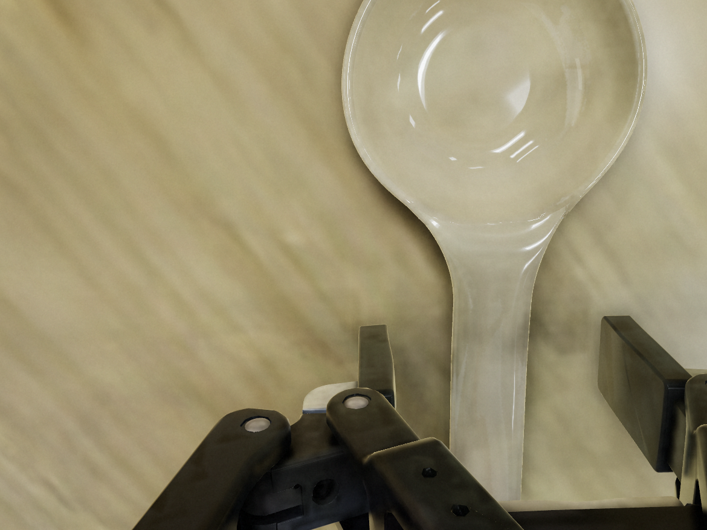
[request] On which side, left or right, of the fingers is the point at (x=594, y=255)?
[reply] Right.
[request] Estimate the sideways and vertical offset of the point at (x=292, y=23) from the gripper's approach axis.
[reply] 0.051 m left, 0.082 m up.
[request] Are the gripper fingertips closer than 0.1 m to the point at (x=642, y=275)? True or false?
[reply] True.
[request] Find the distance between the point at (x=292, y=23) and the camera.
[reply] Approx. 0.152 m.
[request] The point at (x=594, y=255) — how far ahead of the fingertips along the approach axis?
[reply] Approx. 0.006 m.
